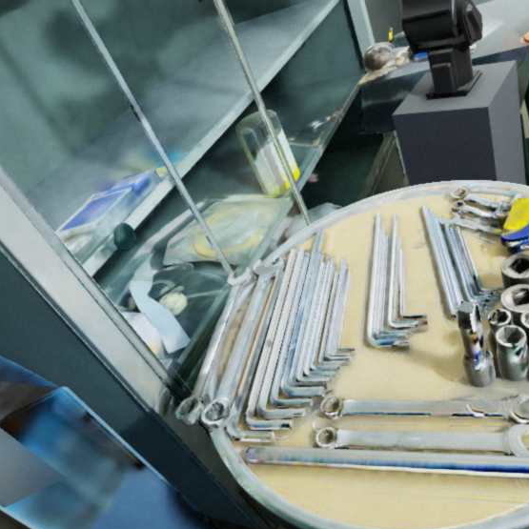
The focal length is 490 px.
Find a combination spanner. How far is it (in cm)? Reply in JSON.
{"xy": [492, 410], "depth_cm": 34.1}
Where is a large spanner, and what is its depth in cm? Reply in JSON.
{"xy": [230, 371], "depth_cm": 45.0}
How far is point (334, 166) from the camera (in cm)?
163.1
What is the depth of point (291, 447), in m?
0.367
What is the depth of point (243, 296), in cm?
54.4
